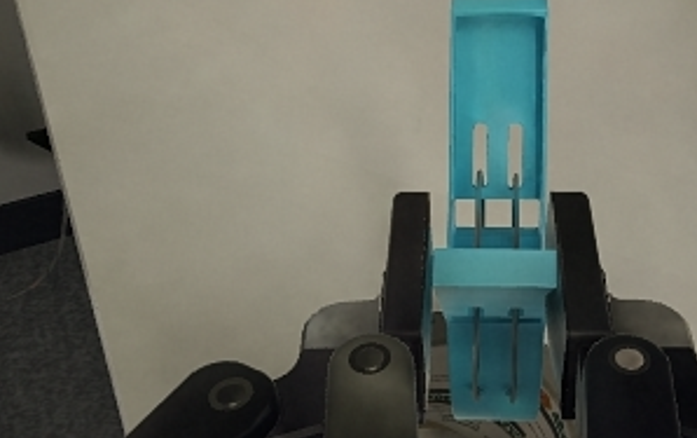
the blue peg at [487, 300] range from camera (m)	0.157
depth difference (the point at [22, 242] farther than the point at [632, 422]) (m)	1.129
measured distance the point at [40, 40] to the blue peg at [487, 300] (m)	0.378
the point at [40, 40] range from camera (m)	0.468
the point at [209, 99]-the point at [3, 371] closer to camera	point at [209, 99]
